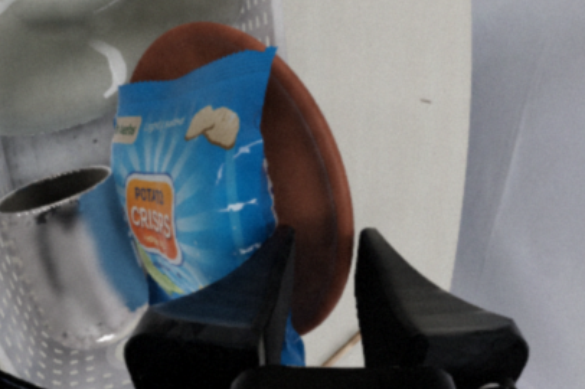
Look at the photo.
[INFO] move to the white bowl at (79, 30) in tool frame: Left: 13.1 cm, then up: 8.5 cm, then forward: 6.7 cm
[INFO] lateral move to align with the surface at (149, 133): Left: 7.6 cm
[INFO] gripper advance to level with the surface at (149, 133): 3.6 cm
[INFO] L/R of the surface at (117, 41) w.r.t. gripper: Left
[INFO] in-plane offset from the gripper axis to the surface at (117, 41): Left: 11.3 cm, then up: 7.6 cm
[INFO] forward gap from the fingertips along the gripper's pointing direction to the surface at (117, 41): 7.8 cm
